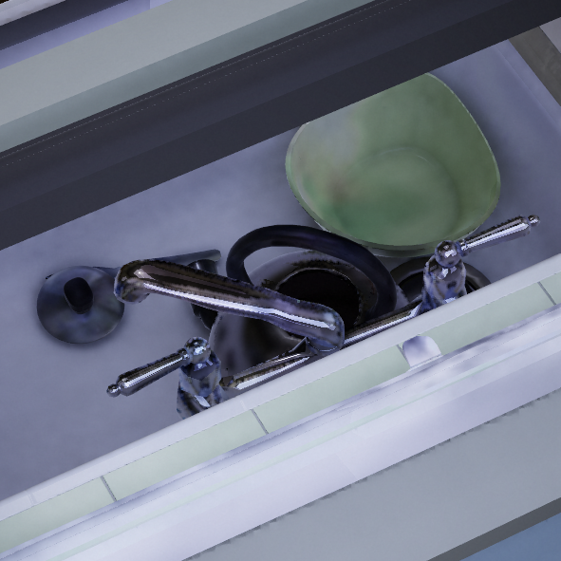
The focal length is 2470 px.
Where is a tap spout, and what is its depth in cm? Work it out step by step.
Location: (144, 271)
Opposite edges: (117, 274), (344, 334)
Apparent size = sqrt((344 - 117)**2 + (334 - 274)**2) = 235 px
Physical size ~ 17.1 cm
Depth = focal length * physical size / apparent size = 2470 * 17.1 / 235 = 179.7 cm
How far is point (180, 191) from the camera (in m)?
2.268
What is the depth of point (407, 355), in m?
1.592
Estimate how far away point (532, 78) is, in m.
2.165
